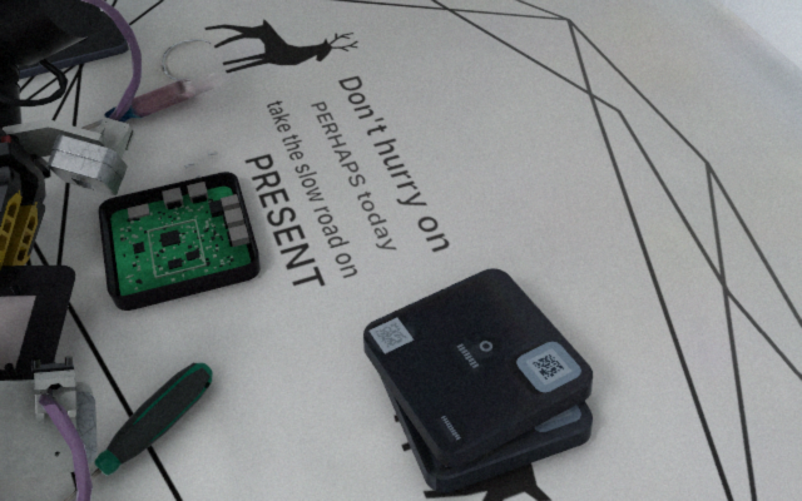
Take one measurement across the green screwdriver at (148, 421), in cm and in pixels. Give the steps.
Physical size ~ 2.3 cm
Edges: (136, 409), (162, 435)
Size in the image = sqrt((162 - 136)**2 + (435 - 409)**2) = 37 px
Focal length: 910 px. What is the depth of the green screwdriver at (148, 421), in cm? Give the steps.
Depth = focal length * physical size / size in the image = 910 * 2.3 / 37 = 56.6 cm
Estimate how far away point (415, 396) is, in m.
0.54
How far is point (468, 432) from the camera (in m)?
0.53
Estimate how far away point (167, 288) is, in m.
0.65
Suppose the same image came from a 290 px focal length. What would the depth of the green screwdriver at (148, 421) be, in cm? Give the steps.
Depth = focal length * physical size / size in the image = 290 * 2.3 / 37 = 18.0 cm
